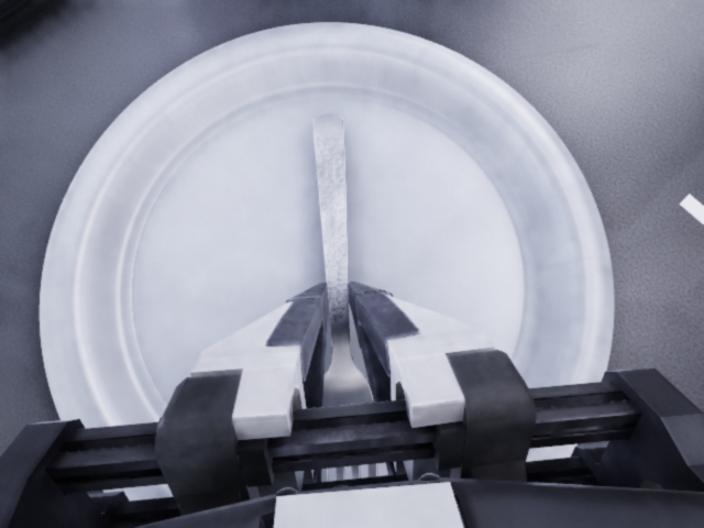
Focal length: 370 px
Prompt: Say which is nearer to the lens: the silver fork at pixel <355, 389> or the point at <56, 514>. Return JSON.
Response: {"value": "point at <56, 514>"}

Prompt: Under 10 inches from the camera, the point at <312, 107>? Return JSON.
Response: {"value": true}

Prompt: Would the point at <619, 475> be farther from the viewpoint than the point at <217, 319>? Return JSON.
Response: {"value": false}

